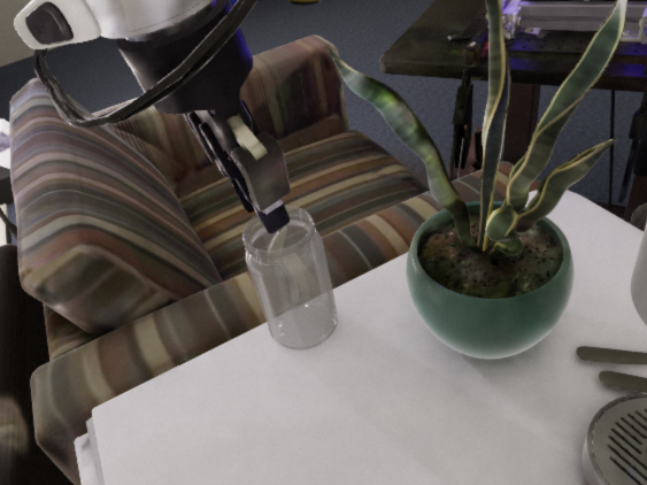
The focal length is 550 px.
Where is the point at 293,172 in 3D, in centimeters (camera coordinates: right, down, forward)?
(-6.8, -15.6, 124.5)

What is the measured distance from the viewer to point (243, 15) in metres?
0.265

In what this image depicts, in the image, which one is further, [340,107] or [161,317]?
[340,107]

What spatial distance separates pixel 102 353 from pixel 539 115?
1.873 metres

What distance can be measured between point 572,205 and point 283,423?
425 millimetres

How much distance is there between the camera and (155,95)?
11.86 inches

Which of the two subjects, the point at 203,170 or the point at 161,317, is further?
the point at 203,170

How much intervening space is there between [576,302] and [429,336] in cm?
14.9

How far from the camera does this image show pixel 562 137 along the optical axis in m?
1.955

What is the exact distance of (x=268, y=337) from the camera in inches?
23.21

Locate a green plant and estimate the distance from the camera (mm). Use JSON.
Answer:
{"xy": [480, 264], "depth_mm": 493}

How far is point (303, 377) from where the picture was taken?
1.784ft

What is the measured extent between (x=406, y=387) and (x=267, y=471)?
0.146 metres

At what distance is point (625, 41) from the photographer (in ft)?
2.699

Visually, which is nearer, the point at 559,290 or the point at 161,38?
the point at 161,38

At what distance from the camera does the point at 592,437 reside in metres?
0.440

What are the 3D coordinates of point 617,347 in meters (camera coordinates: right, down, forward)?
(0.268, 0.096, 0.516)

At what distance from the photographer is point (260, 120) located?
1280 millimetres
